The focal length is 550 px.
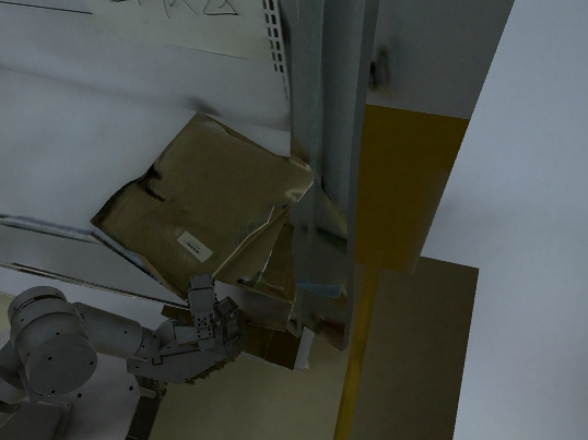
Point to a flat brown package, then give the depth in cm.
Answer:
(169, 227), 88.1 cm

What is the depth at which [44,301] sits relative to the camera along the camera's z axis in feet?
1.912

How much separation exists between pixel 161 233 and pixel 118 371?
796 millimetres

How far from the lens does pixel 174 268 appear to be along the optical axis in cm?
85.4

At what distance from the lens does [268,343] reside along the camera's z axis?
141.3cm

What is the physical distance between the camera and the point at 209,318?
731 mm

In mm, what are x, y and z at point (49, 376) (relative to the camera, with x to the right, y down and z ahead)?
(-240, 153, 539)

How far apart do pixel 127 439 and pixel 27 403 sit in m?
0.350

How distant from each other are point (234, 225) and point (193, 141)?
0.556ft

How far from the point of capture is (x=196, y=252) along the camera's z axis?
0.864m

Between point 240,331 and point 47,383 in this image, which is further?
point 240,331

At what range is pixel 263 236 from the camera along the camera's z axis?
896 mm

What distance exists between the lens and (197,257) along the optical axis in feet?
2.826

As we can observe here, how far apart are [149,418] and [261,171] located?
3.440 feet

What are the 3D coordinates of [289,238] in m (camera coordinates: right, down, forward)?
(-0.010, 0.036, 1.056)

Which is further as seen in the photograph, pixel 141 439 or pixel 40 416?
pixel 141 439

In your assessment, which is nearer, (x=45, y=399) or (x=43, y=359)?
(x=43, y=359)

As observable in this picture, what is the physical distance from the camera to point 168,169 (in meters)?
0.918
